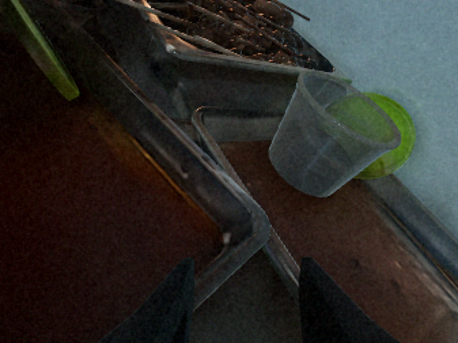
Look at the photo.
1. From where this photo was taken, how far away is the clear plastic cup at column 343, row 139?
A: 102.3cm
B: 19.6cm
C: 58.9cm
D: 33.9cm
D
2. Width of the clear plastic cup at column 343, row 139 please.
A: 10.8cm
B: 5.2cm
A
